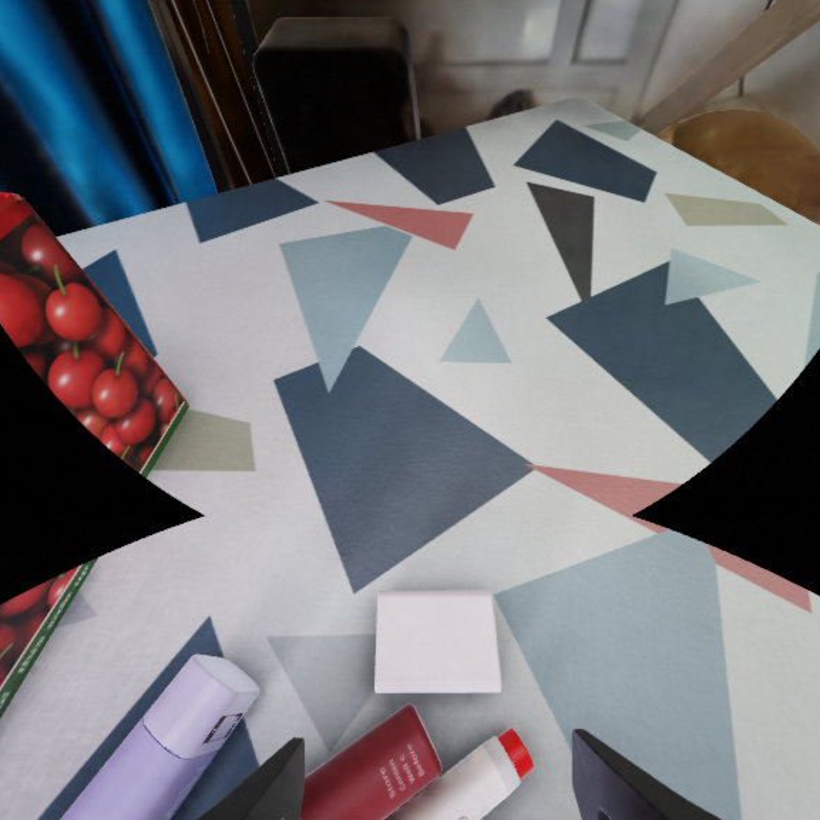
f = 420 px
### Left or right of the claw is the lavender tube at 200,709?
Left

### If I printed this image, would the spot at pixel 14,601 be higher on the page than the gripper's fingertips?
Yes

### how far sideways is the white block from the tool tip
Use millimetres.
7 millimetres to the right

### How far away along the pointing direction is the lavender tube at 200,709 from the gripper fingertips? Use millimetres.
29 millimetres

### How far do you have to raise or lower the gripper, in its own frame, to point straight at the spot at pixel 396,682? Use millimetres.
11 millimetres down

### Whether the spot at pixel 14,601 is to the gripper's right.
No

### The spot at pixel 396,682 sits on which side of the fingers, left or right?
Left

